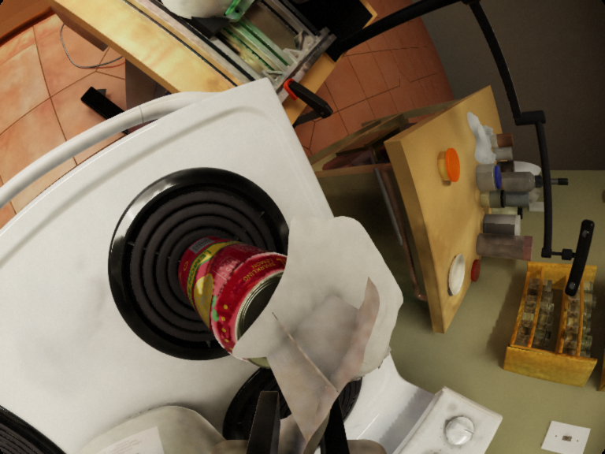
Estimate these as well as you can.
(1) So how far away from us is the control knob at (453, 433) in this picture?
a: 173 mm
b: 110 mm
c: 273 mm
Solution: c: 273 mm
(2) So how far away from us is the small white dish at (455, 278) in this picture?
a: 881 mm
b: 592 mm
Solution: b: 592 mm
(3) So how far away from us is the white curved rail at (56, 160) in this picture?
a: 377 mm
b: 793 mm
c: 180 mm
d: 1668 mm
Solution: c: 180 mm
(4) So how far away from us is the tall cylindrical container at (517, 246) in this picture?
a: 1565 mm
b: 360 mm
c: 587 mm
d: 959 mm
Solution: c: 587 mm
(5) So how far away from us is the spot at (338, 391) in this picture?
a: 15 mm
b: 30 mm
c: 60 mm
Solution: c: 60 mm
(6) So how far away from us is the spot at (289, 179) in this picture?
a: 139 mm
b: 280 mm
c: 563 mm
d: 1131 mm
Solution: b: 280 mm
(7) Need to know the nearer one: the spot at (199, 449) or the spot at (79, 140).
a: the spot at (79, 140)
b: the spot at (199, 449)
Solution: b: the spot at (199, 449)
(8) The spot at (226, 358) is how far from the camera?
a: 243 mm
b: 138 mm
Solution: a: 243 mm
